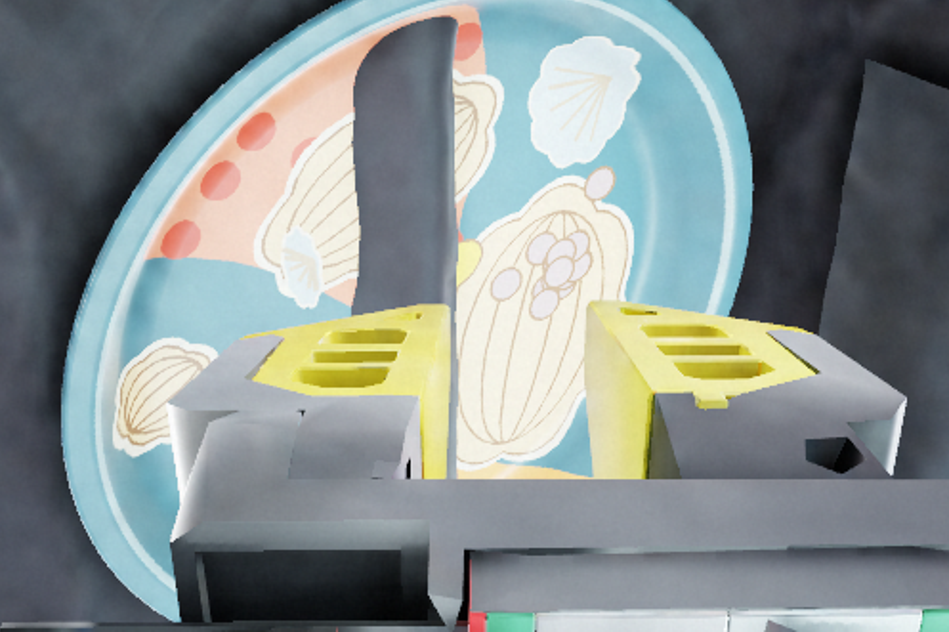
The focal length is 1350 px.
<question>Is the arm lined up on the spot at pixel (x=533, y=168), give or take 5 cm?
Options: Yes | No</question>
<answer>Yes</answer>
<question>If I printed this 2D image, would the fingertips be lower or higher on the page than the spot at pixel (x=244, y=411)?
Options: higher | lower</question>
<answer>higher</answer>
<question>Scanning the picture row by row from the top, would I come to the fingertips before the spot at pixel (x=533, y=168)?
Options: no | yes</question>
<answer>no</answer>
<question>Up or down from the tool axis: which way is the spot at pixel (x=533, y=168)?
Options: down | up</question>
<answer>down</answer>
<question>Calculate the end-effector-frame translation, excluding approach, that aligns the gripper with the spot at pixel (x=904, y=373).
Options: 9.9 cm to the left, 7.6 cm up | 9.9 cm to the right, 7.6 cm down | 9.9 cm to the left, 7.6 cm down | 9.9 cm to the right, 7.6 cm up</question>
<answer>9.9 cm to the right, 7.6 cm down</answer>
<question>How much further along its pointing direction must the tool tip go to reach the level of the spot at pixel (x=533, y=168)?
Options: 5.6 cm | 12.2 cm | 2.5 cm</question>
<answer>12.2 cm</answer>
